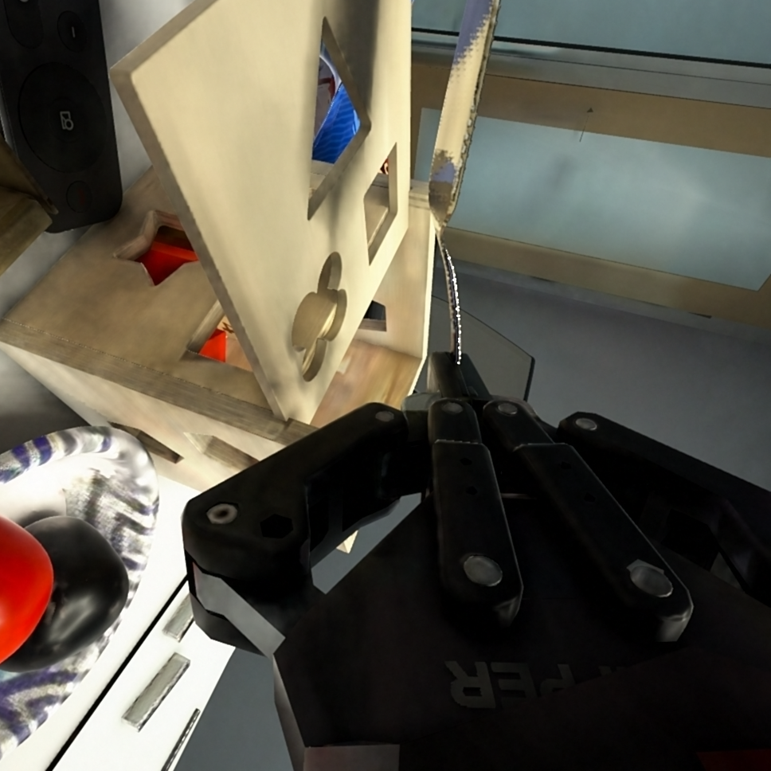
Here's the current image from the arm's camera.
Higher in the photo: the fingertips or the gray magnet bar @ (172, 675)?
The fingertips are higher in the photo.
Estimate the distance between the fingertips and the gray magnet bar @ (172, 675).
38.0 cm away.
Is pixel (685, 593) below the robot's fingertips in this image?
Yes.
